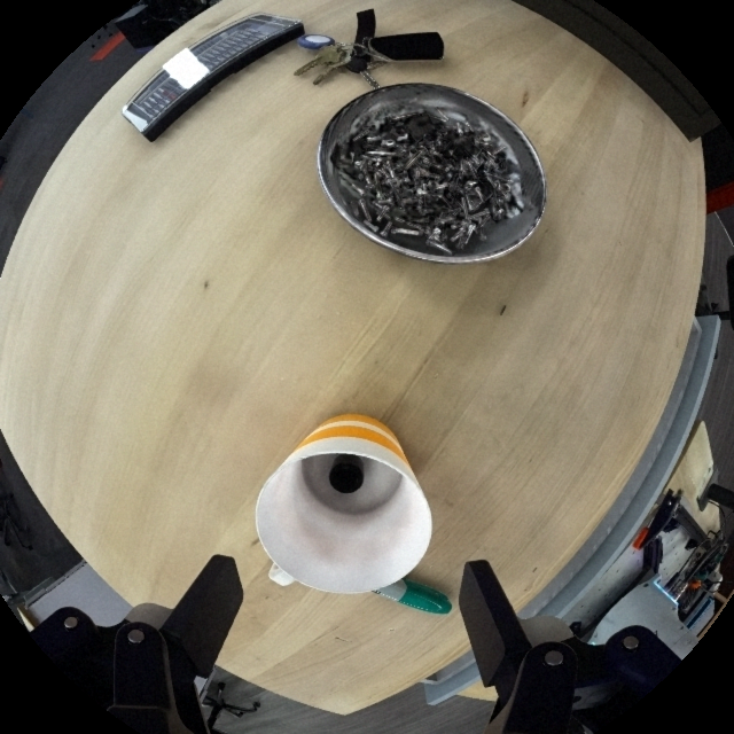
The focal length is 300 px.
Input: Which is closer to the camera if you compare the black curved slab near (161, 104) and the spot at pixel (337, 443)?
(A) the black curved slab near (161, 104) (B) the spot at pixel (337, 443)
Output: (B) the spot at pixel (337, 443)
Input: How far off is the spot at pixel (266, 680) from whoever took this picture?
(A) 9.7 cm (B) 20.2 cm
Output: (B) 20.2 cm
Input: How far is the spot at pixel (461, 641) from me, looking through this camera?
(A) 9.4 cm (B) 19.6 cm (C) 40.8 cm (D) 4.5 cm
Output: (B) 19.6 cm
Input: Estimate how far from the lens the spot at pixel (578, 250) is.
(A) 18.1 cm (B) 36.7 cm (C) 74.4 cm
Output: (A) 18.1 cm
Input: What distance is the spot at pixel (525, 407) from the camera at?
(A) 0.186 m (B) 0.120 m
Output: (A) 0.186 m
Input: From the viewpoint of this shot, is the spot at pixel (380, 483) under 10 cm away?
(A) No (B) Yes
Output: (A) No
